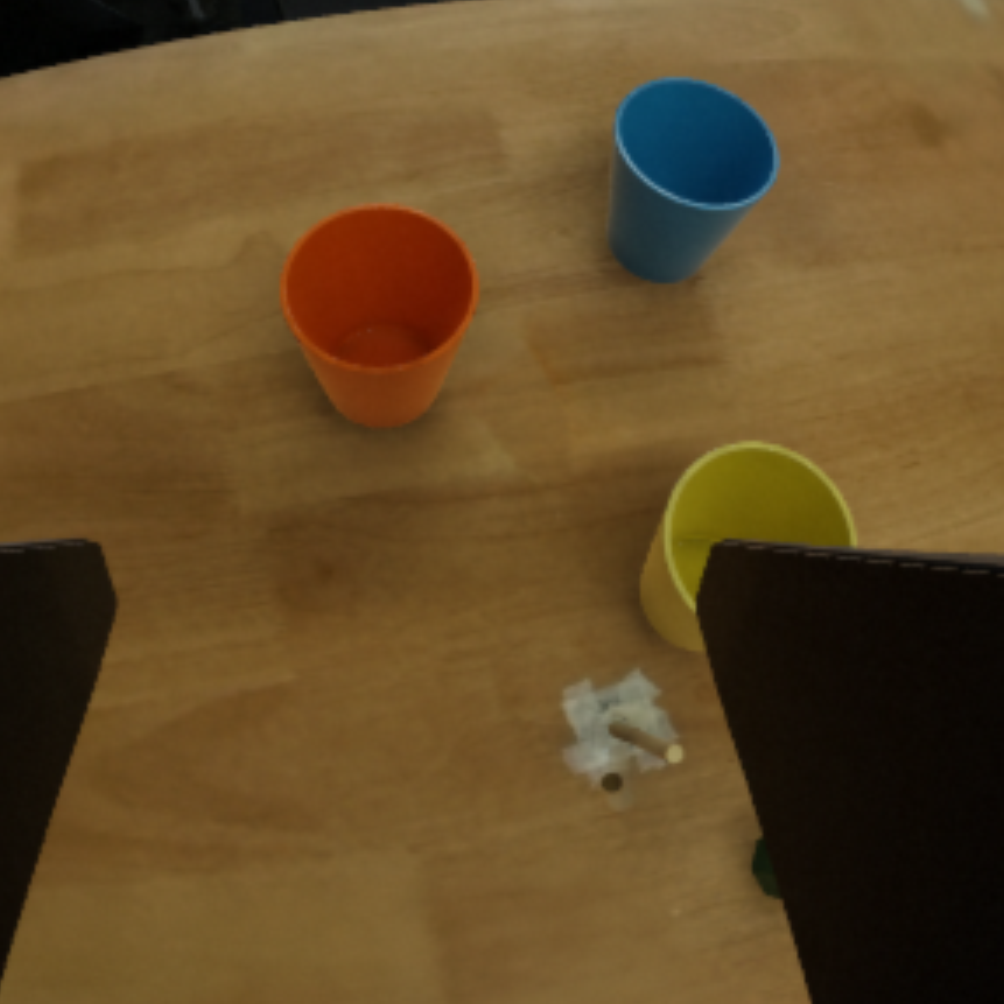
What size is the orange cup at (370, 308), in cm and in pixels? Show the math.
Actual size ≈ 8.5 cm
Opposite edges: (329, 398), (416, 209)
Size in pixels = √((416 − 329)² + (398 − 209)²) = 208 px
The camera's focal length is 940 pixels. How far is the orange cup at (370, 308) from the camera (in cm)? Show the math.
Depth = focal length × actual size / size in pixels = 940 × 8.5 / 208 = 38.4 cm
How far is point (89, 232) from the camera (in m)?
0.47
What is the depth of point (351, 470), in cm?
41.8
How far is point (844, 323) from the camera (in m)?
0.45
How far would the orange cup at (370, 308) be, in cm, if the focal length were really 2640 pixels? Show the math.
Depth = focal length × actual size / size in pixels = 2640 × 8.5 / 208 = 107.9 cm
